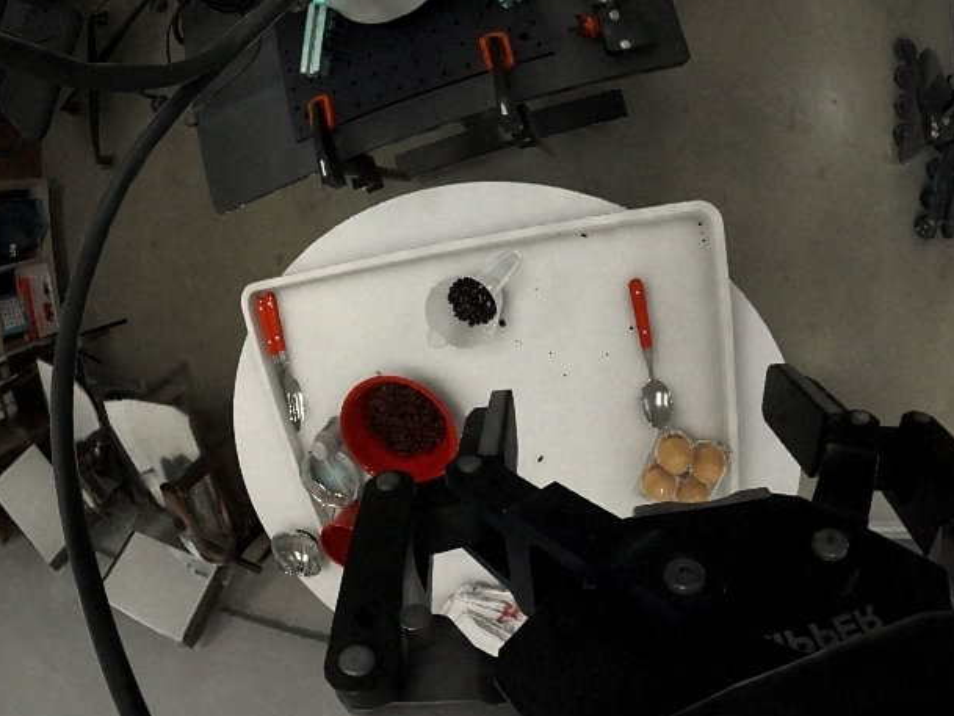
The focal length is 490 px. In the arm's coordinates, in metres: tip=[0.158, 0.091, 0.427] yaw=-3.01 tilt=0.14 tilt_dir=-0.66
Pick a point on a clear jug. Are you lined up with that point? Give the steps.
Clear jug: pixel (459, 336)
Going straight down, the gripper lands at: (598, 254)
Error right in the picture ≈ -0.166 m
Error up in the picture ≈ -0.078 m
Picture right, in the arm's axes = (cos(yaw), sin(yaw)) = (cos(-3.01), sin(-3.01)) = (-0.991, -0.131)
Picture up, in the arm's axes = (-sin(yaw), cos(yaw)) = (0.131, -0.991)
Move = error right × picture right + error up × picture up = -0.166 × (-0.991, -0.131) + (-0.078) × (0.131, -0.991) = (0.154, 0.099) m
Goal = tip + move = (0.158, 0.091) + (0.154, 0.099) = (0.312, 0.190) m
Length of the move = √(0.154² + 0.099²) = 0.183 m
Lined up (within 0.02 m)? 0.183 ≥ 0.02, so no
